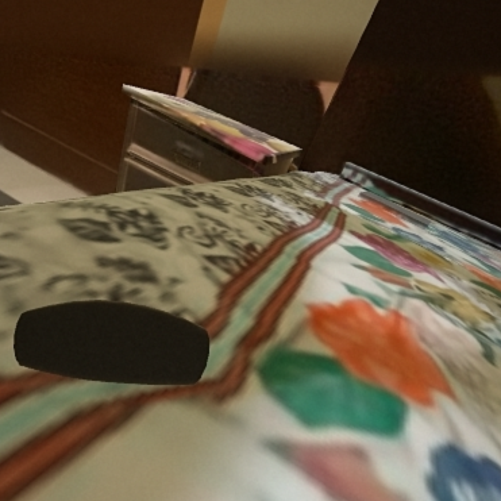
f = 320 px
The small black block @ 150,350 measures 0.03 meters across.
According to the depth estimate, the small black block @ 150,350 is 0.11 meters from the camera.
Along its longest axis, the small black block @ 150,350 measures 0.07 meters.
